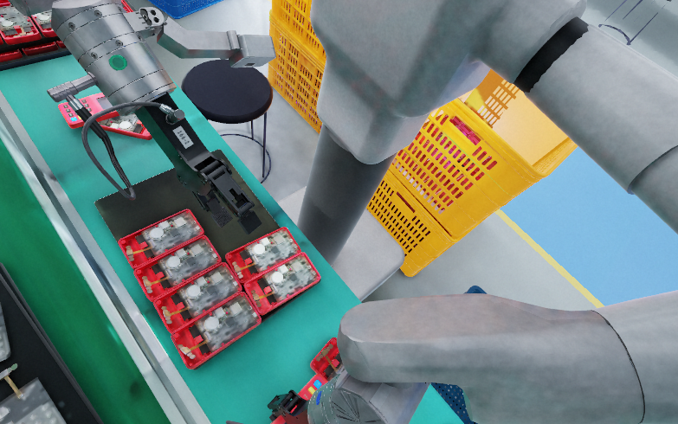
| the point at (234,99) z-depth | 121 cm |
| depth at the point at (493,65) | 39 cm |
| the point at (506,29) or the point at (233,303) nearer camera | the point at (506,29) |
| the point at (29,195) distance from lens | 59 cm |
| the point at (473,205) distance from lens | 106 cm |
| depth to the point at (385,83) | 45 cm |
